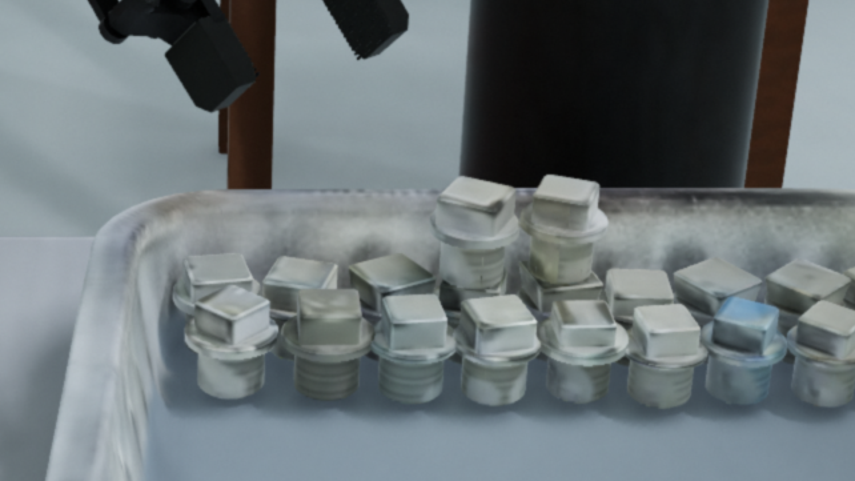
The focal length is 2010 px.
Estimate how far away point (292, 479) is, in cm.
55.9
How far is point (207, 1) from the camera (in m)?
0.490
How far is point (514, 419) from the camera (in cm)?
59.9
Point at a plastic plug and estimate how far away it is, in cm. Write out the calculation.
Location: (558, 205)
Opposite edges: (554, 283), (570, 178)
Apparent span = sqrt((570 - 554)^2 + (283 - 178)^2) = 106 px
True span: about 3.3 cm
Depth = focal length * true span / apparent span = 2010 * 3.3 / 106 = 62.6 cm
